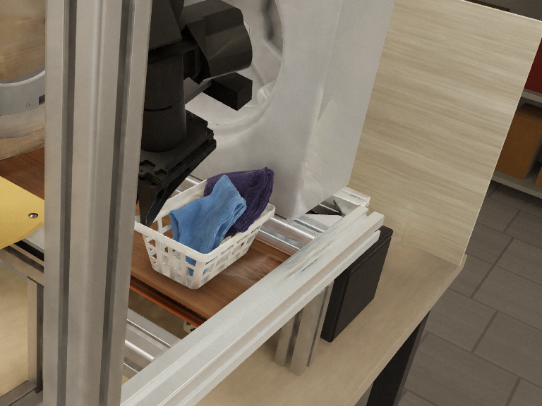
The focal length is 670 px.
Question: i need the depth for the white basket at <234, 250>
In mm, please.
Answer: 812 millimetres

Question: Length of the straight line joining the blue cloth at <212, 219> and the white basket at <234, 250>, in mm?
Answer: 92 millimetres

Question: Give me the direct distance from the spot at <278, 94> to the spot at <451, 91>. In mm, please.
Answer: 387 millimetres

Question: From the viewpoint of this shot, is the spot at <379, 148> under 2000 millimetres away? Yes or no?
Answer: yes

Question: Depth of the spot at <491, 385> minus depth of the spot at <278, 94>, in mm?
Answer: 1235 millimetres

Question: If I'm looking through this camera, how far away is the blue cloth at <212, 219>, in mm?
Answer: 732 millimetres

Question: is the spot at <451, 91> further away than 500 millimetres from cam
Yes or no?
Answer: yes

